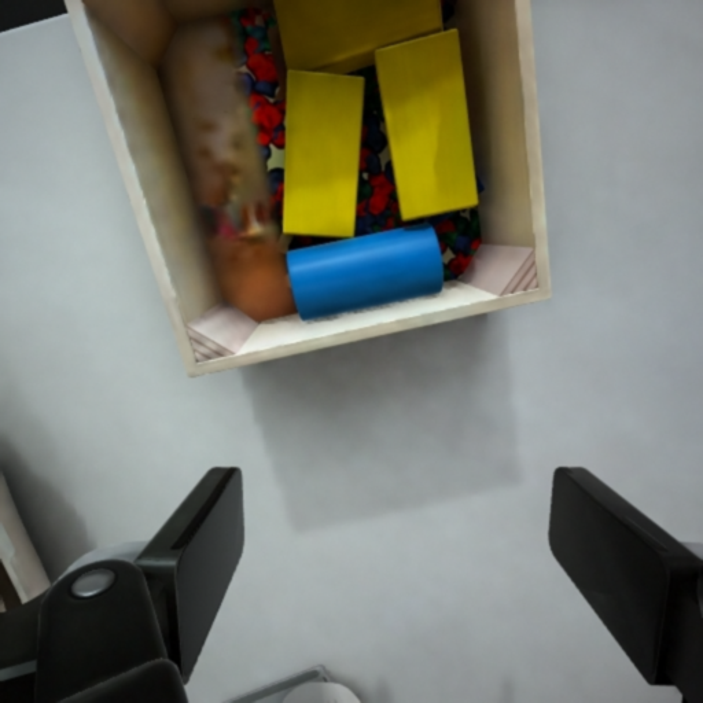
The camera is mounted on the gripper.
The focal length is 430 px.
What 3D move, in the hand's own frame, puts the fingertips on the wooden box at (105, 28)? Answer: left 8.7 centimeters / up 13.0 centimeters / forward 4.2 centimeters
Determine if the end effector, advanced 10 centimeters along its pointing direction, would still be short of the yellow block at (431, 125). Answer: nope
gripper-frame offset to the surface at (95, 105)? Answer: left 11.9 centimeters / up 12.7 centimeters / forward 9.1 centimeters
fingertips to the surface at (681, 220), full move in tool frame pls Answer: right 14.9 centimeters / up 8.3 centimeters / forward 11.1 centimeters
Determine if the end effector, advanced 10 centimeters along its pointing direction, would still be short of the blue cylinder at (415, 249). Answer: nope
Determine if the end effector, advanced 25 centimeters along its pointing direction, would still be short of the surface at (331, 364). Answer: nope
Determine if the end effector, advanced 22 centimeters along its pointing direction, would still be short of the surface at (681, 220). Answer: nope
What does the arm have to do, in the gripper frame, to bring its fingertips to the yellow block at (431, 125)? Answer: right 1.9 centimeters / up 11.0 centimeters / forward 6.4 centimeters
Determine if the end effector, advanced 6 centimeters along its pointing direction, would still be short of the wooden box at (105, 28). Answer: nope
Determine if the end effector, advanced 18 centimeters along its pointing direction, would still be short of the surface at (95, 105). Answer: nope
